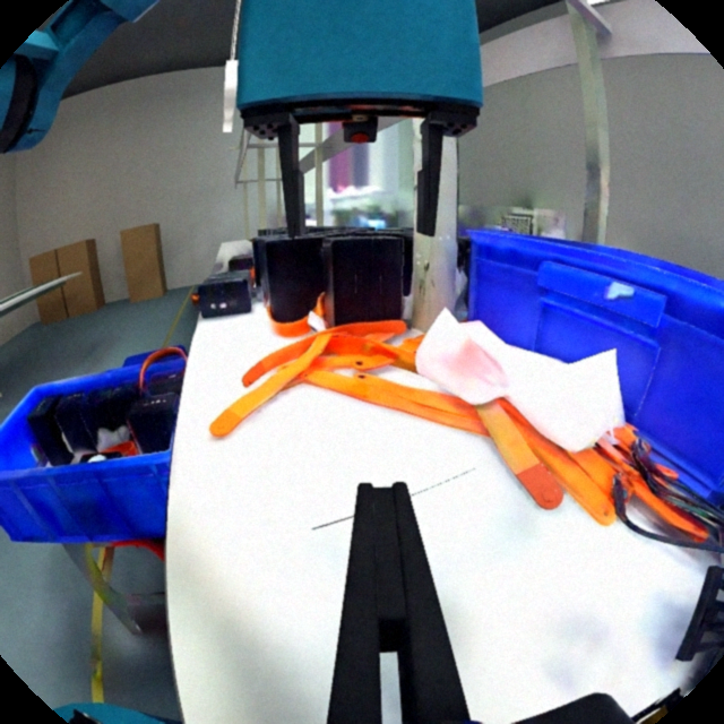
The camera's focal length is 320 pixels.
Find the distance between the black power box at (232,292) and the camera.
a. 10.2 cm
b. 18.2 cm
c. 58.3 cm
d. 32.6 cm
c

From this vantage point, how far off is the flat orange strap at (355,389)?
a. 64.8 cm
b. 32.7 cm
b

Estimate depth: pixel (109,454).
a. 7.5 cm
b. 25.8 cm
c. 13.9 cm
d. 47.9 cm
d

Quick check: how far is the flat orange strap at (355,389) from the black power box at (232,292)?
a. 8.2 cm
b. 23.3 cm
c. 39.2 cm
d. 13.8 cm
c

Work out how far pixel (428,375) is from the camera's viewpoint.
a. 63.0 cm
b. 31.3 cm
b

